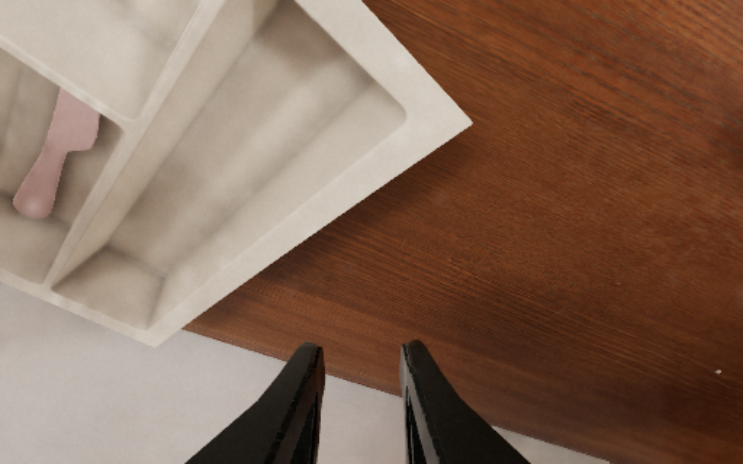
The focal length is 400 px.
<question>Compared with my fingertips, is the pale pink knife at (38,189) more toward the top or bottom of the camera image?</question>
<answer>Top.</answer>
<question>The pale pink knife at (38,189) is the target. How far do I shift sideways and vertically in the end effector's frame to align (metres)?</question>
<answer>0.225 metres left, then 0.017 metres down.</answer>
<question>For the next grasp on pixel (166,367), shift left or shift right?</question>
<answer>Left.</answer>
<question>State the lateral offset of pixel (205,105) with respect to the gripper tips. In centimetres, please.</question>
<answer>8.7 centimetres left.</answer>
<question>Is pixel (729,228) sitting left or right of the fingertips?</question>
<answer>Right.</answer>
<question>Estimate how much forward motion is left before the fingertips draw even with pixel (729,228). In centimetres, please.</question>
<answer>11.7 centimetres.</answer>
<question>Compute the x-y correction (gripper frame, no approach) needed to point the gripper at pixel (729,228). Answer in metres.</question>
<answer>0.213 metres right, then 0.022 metres down.</answer>
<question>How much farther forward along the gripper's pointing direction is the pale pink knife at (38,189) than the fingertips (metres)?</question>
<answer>0.164 metres.</answer>
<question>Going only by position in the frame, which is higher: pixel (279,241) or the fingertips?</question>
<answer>Pixel (279,241).</answer>
